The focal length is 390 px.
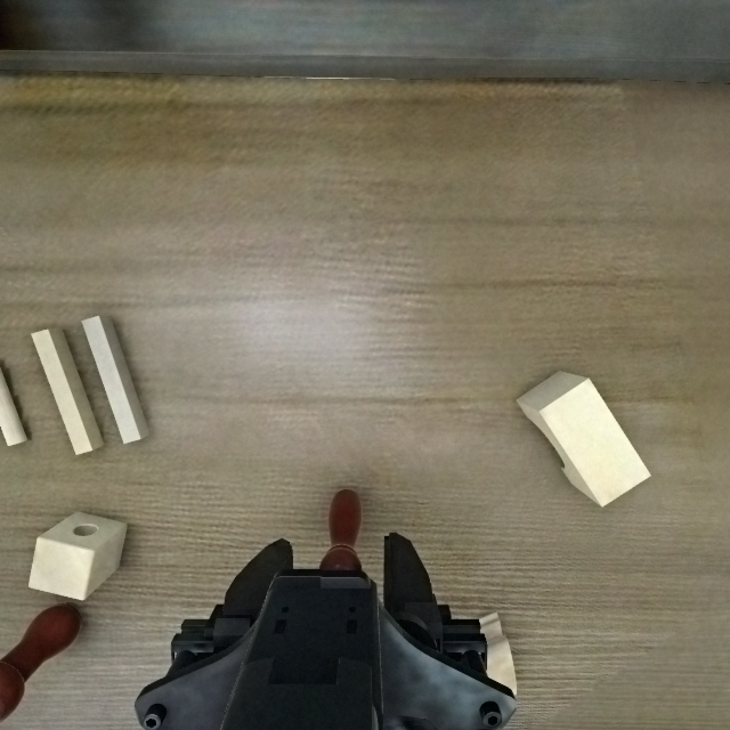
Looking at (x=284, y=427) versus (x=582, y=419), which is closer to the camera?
(x=582, y=419)

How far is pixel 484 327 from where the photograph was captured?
0.219 meters

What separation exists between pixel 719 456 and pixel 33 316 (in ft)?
1.297

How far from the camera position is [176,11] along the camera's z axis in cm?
20.2

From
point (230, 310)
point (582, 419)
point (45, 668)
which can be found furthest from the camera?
point (45, 668)

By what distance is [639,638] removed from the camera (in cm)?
23.9

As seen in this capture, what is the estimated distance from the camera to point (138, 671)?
0.240m

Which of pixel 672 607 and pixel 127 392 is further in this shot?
pixel 672 607

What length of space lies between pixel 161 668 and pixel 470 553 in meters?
0.200

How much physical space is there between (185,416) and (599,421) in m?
0.219

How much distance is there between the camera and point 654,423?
0.226m

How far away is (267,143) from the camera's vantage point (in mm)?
209

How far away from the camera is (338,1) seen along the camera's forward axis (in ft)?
0.662

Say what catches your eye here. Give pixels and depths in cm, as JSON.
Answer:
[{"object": "thick red wooden pin", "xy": [50, 640], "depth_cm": 21.5}, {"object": "light wooden cube", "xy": [96, 541], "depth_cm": 20.8}, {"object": "light wooden square stick", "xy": [80, 405], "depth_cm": 21.5}, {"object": "slim red wooden pin", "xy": [343, 533], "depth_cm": 18.5}]

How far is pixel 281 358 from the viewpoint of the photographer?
8.68 inches

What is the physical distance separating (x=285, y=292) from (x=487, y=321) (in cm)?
11.3

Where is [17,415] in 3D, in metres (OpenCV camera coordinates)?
(-0.194, 0.028, 0.220)

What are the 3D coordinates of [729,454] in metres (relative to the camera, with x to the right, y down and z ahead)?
(0.210, 0.052, 0.228)
